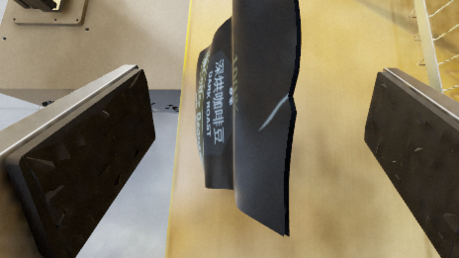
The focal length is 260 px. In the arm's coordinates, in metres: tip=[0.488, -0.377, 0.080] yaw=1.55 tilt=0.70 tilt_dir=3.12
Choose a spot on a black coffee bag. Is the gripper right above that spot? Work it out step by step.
Black coffee bag: at (231, 148)
Going straight down, the gripper lands at: (259, 123)
Gap right in the image ≈ -0.017 m
Gap up in the image ≈ -0.005 m
Image right, in the arm's axes = (cos(yaw), sin(yaw)) = (cos(1.55), sin(1.55)) = (0.021, 1.000)
Image up, in the arm's axes = (-sin(yaw), cos(yaw)) = (-1.000, 0.021)
Move = gap right * image right + gap up * image up = -0.017 * (0.021, 1.000) + (-0.005) * (-1.000, 0.021) = (0.005, -0.017) m
Target = tip + move = (0.488, -0.377) + (0.005, -0.017) = (0.493, -0.394) m
Distance to move = sqrt(0.005^2 + (-0.017)^2) = 0.018 m
Lined up (within 0.02 m)? 0.018 < 0.02, so yes
